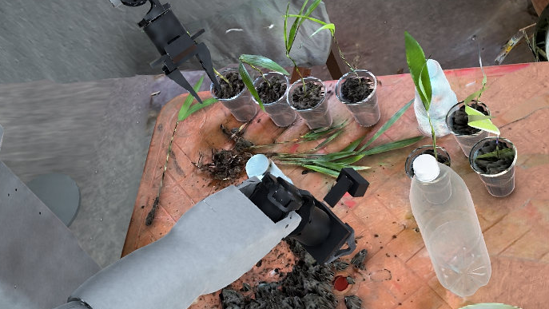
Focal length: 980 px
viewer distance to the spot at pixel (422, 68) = 144 centimetres
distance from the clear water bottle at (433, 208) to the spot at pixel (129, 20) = 94 centimetres
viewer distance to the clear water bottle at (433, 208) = 129 centimetres
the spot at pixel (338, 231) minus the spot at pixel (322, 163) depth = -26 centimetres
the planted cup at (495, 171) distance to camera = 150 centimetres
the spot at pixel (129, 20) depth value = 200 centimetres
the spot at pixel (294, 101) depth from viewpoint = 170 centimetres
